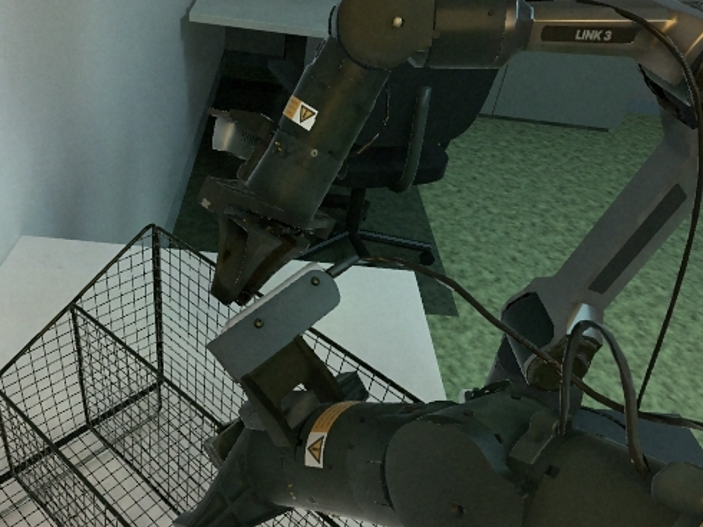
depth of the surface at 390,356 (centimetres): 79.2
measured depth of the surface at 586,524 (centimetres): 18.8
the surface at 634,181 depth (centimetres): 55.5
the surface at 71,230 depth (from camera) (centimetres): 110.7
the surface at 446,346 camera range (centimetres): 199.8
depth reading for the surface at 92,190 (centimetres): 122.7
